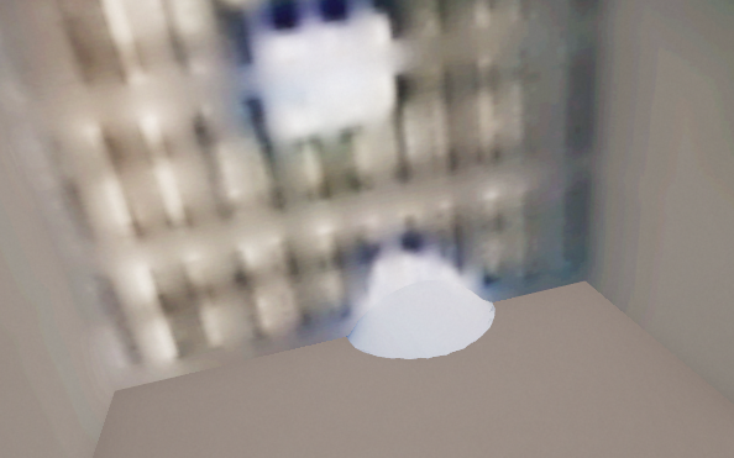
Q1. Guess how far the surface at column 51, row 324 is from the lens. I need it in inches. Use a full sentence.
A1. Seen from the camera, the surface at column 51, row 324 lies at a depth of 11.0 inches.

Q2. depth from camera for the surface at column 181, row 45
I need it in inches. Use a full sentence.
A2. The estimated depth of the surface at column 181, row 45 from the camera is 10.8 inches.

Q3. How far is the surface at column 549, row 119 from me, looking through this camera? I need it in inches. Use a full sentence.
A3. The range from the camera to the surface at column 549, row 119 is 13.0 inches.

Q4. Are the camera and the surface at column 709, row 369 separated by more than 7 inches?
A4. yes

